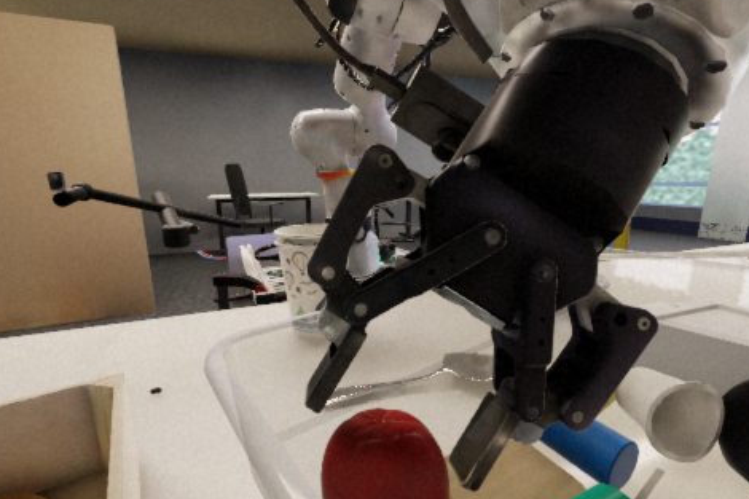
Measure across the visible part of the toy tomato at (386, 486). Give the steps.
Real size: about 5.0 cm
Opposite edges: (321, 486), (449, 486)
Size in the image = 449 - 321 = 128 px
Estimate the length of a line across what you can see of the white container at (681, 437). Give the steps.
Real size: about 4.8 cm
Opposite edges: (658, 450), (677, 378)
Size in the image = sqrt((677 - 658)^2 + (450 - 378)^2) = 74 px
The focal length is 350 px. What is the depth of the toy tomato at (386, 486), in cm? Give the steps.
Distance = focal length * real size / size in the image = 350 * 5.0 / 128 = 13.7 cm
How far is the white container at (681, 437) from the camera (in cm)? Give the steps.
Distance = focal length * real size / size in the image = 350 * 4.8 / 74 = 22.7 cm
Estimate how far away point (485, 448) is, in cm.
14.7
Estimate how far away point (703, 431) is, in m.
0.23
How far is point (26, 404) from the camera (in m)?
0.20
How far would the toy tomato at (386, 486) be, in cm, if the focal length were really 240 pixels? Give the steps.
Distance = focal length * real size / size in the image = 240 * 5.0 / 128 = 9.4 cm
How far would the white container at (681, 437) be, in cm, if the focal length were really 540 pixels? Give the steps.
Distance = focal length * real size / size in the image = 540 * 4.8 / 74 = 35.0 cm
